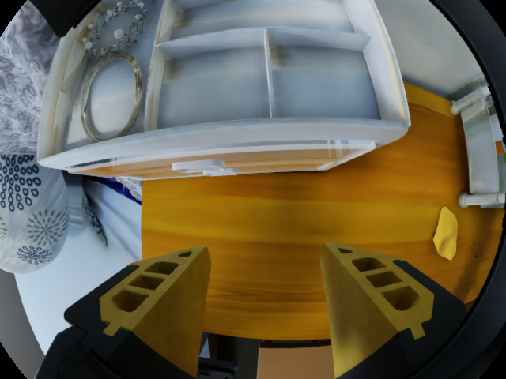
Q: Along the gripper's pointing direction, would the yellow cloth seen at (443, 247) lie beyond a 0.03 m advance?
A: yes
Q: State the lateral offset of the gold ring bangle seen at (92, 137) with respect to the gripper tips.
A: left: 0.109 m
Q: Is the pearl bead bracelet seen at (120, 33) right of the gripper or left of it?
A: left
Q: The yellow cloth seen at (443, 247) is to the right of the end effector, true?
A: yes
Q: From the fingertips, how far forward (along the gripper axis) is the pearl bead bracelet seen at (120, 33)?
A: 0.057 m
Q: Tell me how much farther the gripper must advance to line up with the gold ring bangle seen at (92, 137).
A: 0.030 m
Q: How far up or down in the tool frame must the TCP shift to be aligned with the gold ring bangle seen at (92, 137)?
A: up: 0.055 m
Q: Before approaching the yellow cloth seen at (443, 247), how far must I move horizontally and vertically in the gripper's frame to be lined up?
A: right: 0.289 m / down: 0.106 m
